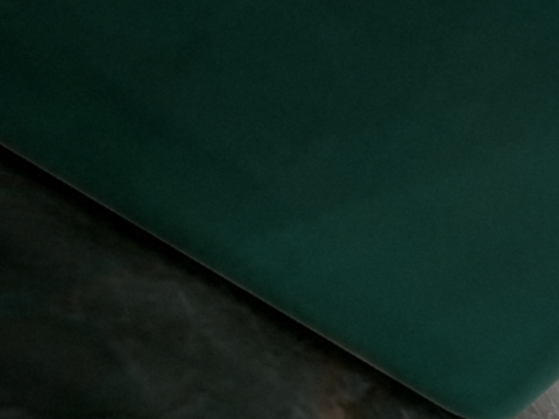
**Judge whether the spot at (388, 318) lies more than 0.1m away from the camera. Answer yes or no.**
no

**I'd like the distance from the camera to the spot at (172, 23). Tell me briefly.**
The camera is 0.049m from the spot at (172, 23).

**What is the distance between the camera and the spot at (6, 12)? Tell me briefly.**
Looks like 0.052m.

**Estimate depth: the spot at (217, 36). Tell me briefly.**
Roughly 0.049m from the viewpoint.

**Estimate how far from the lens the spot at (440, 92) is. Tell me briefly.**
It's roughly 0.048m from the lens.

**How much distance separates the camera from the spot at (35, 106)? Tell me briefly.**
Depth: 0.055m.

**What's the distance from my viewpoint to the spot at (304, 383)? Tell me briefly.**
Depth: 0.054m.

